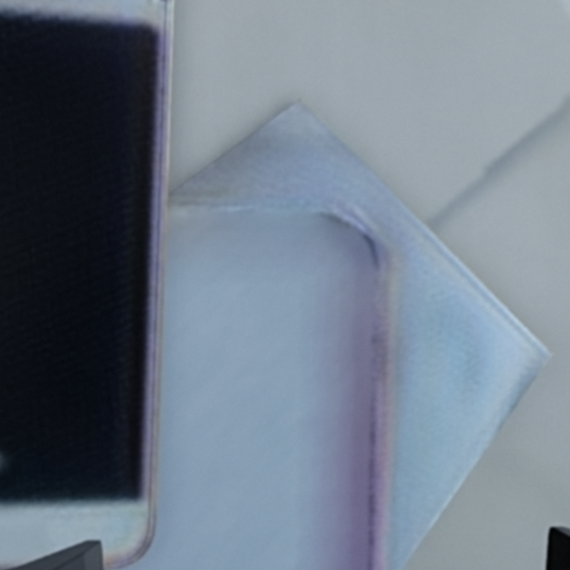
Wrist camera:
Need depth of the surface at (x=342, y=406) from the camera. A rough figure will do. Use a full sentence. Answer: Seen from the camera, the surface at (x=342, y=406) lies at a depth of 0.32 metres.
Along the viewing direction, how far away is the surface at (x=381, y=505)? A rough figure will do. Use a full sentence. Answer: The distance between the lens and the surface at (x=381, y=505) is 0.33 metres.
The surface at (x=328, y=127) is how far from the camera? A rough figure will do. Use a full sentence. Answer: The camera's distance to the surface at (x=328, y=127) comes out to 0.31 metres.
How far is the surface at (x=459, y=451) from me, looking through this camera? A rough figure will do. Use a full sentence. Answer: The camera's distance to the surface at (x=459, y=451) comes out to 0.34 metres.
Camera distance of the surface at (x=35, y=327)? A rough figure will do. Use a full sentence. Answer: The camera is separated from the surface at (x=35, y=327) by 0.29 metres.
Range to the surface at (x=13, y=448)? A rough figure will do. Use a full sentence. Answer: Relative to the camera, the surface at (x=13, y=448) sits at a depth of 0.29 metres.
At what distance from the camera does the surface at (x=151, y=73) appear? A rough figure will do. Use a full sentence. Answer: The surface at (x=151, y=73) is at a depth of 0.29 metres.
